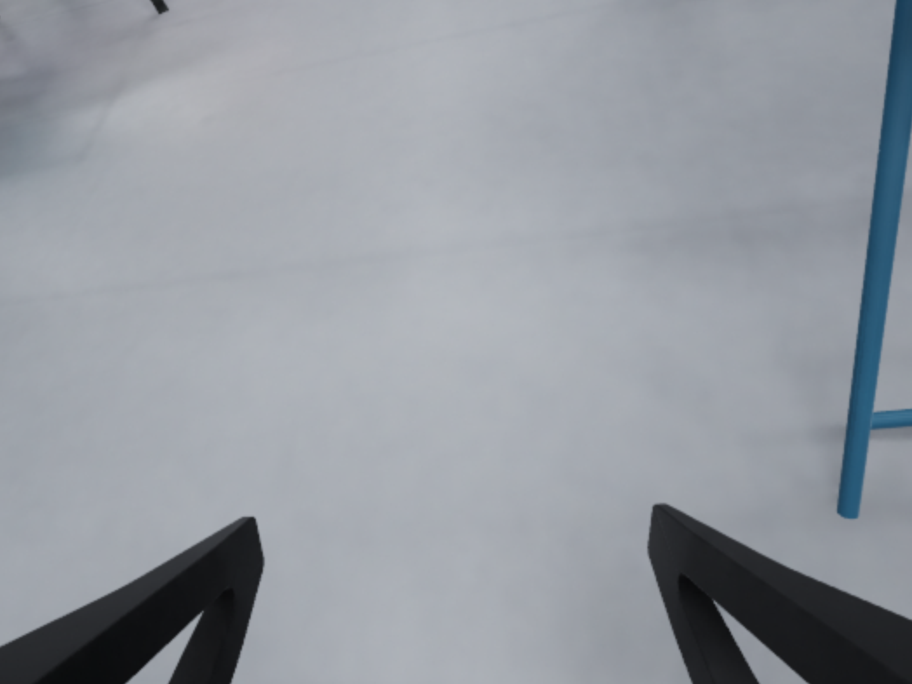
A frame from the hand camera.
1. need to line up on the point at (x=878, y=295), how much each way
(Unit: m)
right by 0.257 m, then up by 0.003 m
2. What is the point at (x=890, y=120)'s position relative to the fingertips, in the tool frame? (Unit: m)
right by 0.237 m, then up by 0.100 m, then forward by 0.195 m
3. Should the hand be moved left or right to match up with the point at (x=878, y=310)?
right
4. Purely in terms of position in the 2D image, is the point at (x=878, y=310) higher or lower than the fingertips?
higher
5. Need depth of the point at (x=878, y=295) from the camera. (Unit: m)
approx. 0.295 m
